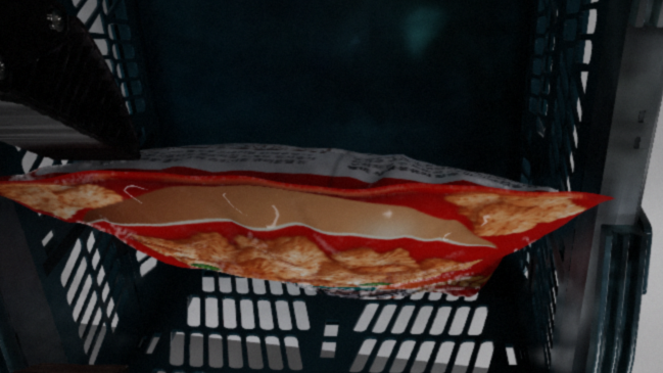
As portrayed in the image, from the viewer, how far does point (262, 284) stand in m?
0.395

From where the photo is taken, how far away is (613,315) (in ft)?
0.594

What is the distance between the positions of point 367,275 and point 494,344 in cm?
12.7

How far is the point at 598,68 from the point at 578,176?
0.113 feet

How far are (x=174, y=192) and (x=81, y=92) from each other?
0.113 feet

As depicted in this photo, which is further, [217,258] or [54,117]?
[217,258]

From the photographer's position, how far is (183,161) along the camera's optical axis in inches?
7.27

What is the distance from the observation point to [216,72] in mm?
329

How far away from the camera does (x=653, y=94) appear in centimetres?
15.6

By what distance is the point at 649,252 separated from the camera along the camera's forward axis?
0.561 feet

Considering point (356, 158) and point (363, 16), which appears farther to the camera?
point (363, 16)

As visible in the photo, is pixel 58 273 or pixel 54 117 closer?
pixel 54 117

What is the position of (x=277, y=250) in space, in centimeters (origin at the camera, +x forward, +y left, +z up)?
(19.0, 1.5, -1.8)

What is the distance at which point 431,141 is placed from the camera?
333mm

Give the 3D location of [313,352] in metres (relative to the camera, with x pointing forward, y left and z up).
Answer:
(0.306, 0.008, -0.077)

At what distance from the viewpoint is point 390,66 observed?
1.042 feet

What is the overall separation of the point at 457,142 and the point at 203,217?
0.180 metres
